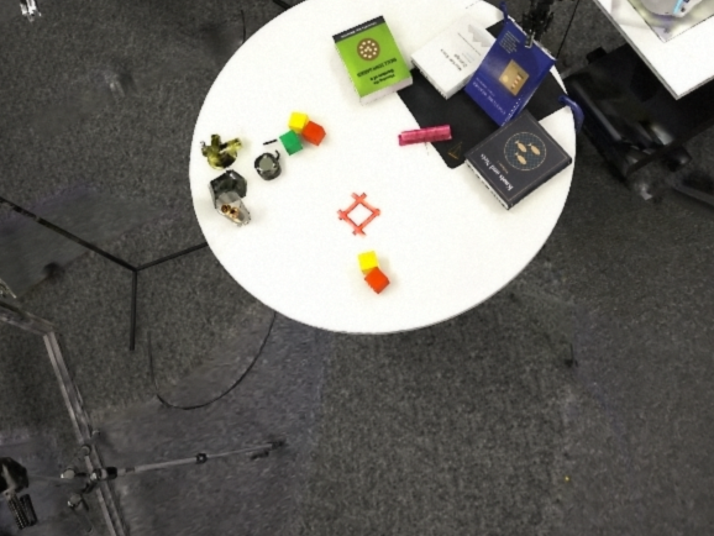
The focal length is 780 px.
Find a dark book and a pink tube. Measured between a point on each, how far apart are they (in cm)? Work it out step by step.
Dark book: pixel (519, 161), depth ~ 227.4 cm
Pink tube: pixel (420, 137), depth ~ 237.2 cm
Offset across the image ~ 29.8 cm
Depth offset = 237.2 - 227.4 = 9.8 cm
Distance = sqrt(offset across the image**2 + depth offset**2) = sqrt(29.8**2 + 9.8**2) = 31.4 cm
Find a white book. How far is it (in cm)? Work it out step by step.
Position in the image: (453, 68)
Edges: (427, 79), (485, 28)
Apparent span = sqrt((485 - 427)**2 + (79 - 28)**2) = 77 px
Actual span ~ 24.3 cm
Depth = focal length * actual span / apparent span = 780 * 24.3 / 77 = 246.2 cm
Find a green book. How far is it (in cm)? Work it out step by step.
Position in the image: (355, 48)
Edges: (347, 71), (398, 48)
Apparent span = sqrt((398 - 347)**2 + (71 - 48)**2) = 56 px
Actual span ~ 17.7 cm
Depth = focal length * actual span / apparent span = 780 * 17.7 / 56 = 246.5 cm
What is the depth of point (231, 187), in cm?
235.4
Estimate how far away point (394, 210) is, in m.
2.317
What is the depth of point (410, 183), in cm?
234.2
